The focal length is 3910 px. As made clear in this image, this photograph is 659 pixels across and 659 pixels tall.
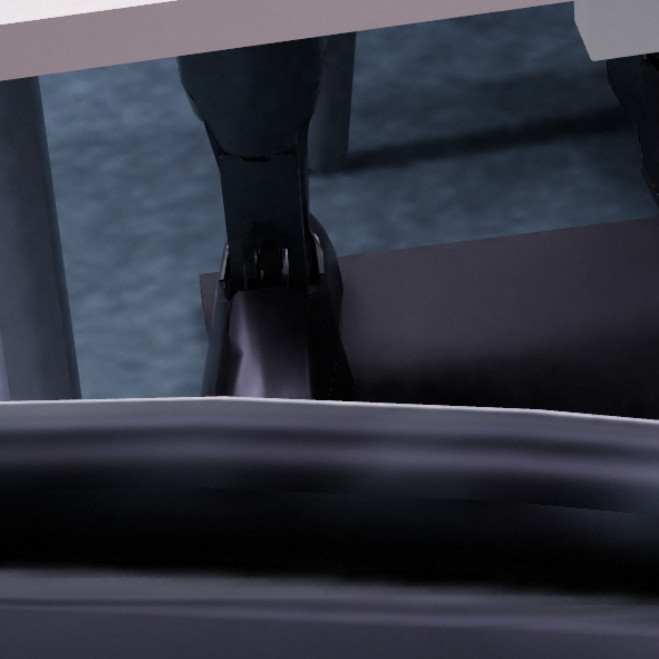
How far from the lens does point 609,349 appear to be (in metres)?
1.886

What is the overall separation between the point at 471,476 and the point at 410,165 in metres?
1.556

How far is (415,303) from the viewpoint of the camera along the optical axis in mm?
1930

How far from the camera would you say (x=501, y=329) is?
6.254 ft

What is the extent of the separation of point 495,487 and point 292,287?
52.76 inches

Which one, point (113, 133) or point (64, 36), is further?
point (113, 133)

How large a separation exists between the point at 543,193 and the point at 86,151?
0.252 meters

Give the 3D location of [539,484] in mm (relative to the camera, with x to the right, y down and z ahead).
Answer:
(28, 20, 514)

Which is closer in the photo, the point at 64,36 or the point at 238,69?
the point at 64,36

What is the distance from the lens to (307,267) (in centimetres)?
187.8

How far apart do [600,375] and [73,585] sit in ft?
4.415

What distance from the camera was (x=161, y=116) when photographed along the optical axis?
212.7 cm

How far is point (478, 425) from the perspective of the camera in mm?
521

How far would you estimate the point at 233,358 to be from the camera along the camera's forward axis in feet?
6.046

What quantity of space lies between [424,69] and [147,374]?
1.013 ft

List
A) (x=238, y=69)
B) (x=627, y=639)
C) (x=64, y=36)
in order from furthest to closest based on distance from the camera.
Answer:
(x=238, y=69) > (x=64, y=36) > (x=627, y=639)

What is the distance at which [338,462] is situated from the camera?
52.1cm

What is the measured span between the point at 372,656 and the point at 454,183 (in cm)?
153.8

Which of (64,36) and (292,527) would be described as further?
(64,36)

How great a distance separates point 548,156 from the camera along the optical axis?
6.778 ft

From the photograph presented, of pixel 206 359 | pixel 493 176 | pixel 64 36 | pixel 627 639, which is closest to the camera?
pixel 627 639

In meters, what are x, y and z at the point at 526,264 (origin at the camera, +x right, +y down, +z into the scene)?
(0.099, -0.032, 1.951)

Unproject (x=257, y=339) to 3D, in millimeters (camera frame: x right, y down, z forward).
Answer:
(-34, 5, 1844)
